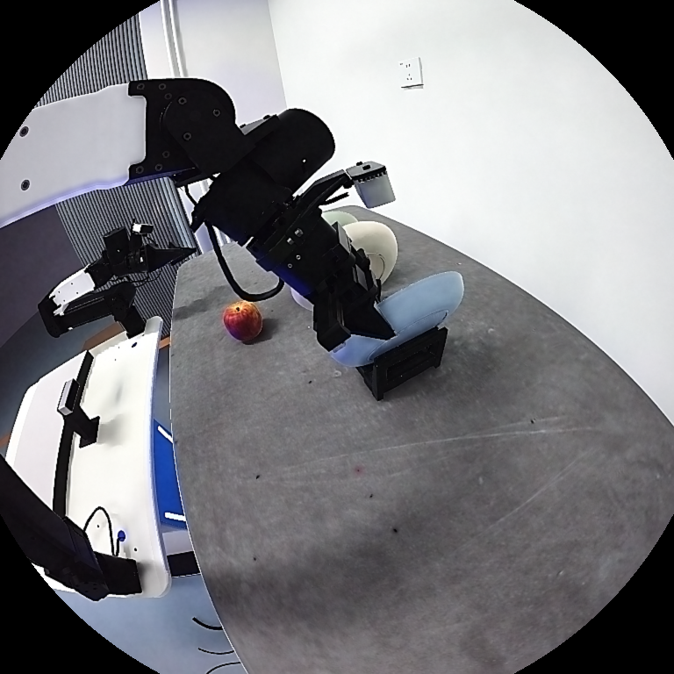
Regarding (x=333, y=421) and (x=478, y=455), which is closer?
(x=478, y=455)

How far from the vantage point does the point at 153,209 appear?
121.4 cm

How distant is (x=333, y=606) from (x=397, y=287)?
1.842 ft

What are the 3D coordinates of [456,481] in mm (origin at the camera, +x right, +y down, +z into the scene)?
(145, 174, 261)

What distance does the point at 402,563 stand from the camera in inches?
7.96

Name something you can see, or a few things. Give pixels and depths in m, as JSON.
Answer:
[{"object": "black plate rack", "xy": [393, 366], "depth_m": 0.388}]

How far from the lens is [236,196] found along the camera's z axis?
0.14m

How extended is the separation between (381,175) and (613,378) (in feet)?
1.79

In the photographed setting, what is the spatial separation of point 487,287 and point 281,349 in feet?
1.51

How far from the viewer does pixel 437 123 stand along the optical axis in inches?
18.60

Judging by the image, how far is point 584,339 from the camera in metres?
0.37

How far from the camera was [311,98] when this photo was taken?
0.87 meters

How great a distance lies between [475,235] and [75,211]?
2.06 meters

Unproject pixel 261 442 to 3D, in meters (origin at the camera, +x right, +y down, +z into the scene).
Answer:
(-0.104, 0.147, 0.334)

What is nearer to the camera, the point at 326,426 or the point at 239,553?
the point at 239,553

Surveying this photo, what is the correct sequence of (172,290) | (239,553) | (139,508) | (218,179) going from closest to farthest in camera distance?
(218,179) → (239,553) → (139,508) → (172,290)

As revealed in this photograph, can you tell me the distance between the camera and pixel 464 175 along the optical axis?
1.650ft

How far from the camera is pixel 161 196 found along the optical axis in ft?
3.91
